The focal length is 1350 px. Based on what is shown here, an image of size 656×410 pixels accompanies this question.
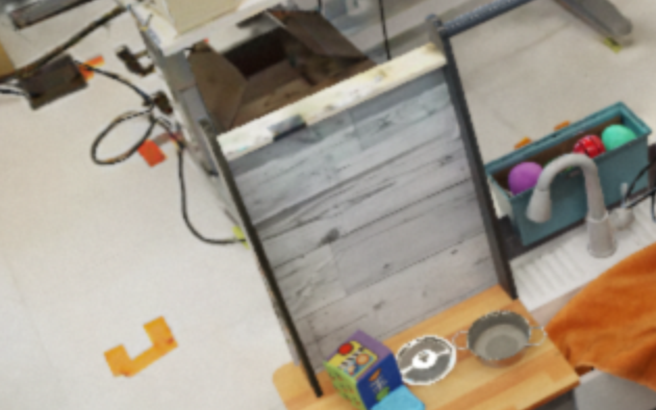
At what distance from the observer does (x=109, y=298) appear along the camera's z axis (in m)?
3.237

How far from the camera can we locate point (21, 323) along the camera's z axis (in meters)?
3.251

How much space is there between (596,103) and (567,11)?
0.411 meters

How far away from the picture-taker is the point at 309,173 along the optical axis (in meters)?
1.893

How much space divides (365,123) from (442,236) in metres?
0.268

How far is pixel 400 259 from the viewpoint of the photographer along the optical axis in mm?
2050

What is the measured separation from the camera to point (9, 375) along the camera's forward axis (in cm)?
313.5

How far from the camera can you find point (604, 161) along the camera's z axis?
207.6 centimetres

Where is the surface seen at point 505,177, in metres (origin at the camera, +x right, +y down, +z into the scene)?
(0.280, -0.043, 2.127)

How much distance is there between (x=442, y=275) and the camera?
209.9 centimetres

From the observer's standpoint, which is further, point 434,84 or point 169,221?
point 169,221

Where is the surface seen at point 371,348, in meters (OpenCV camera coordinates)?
(0.065, 0.213, 2.012)

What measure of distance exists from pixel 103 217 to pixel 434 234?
158.7 centimetres

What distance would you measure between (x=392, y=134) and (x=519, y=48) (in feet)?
5.647

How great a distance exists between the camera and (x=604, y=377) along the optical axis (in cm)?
199.1
